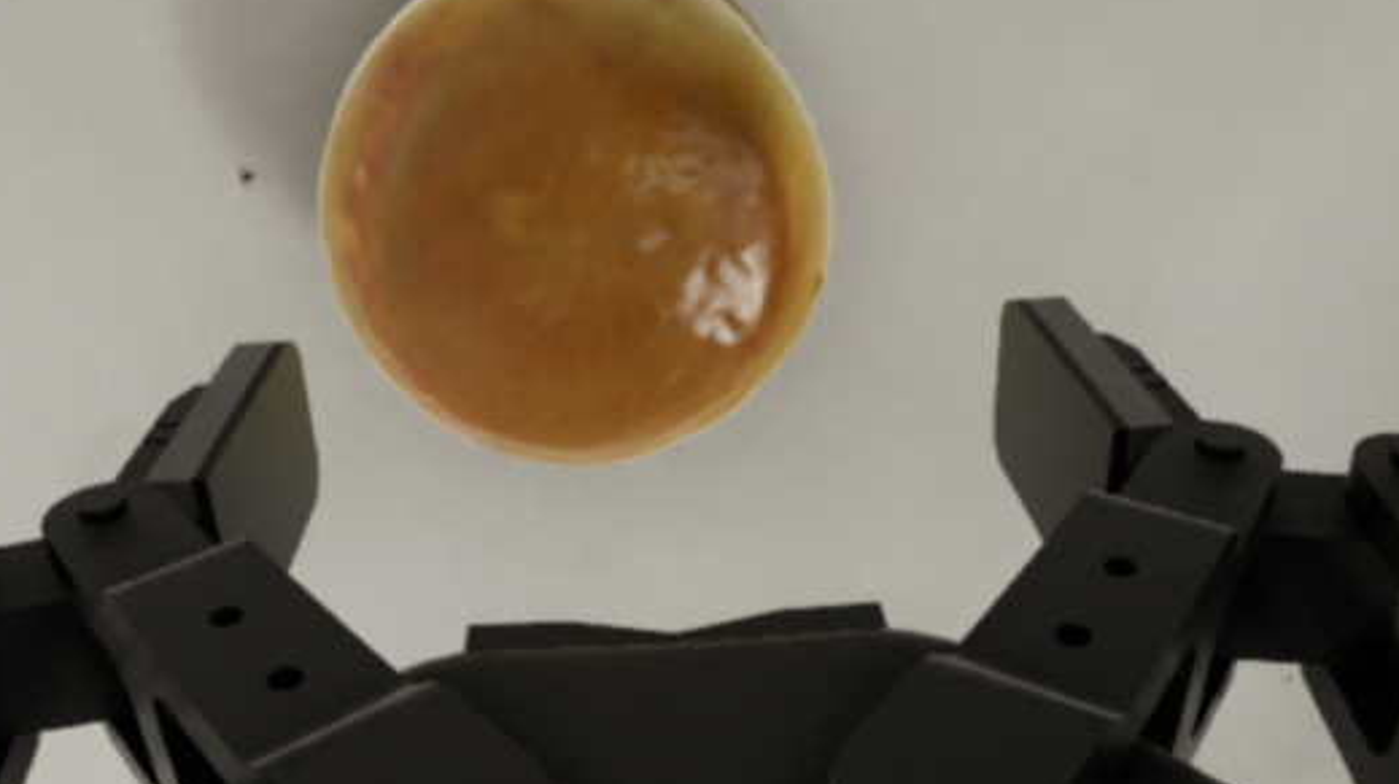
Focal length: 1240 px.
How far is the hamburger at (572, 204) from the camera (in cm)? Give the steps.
Physical size ~ 7.7 cm
Opposite edges: (357, 339), (784, 72)
Size in the image = sqrt((784 - 357)**2 + (339 - 72)**2) = 504 px
Depth = focal length * physical size / size in the image = 1240 * 7.7 / 504 = 18.9 cm
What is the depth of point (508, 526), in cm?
27.0
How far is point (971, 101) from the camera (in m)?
0.23
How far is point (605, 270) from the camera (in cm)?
18.1
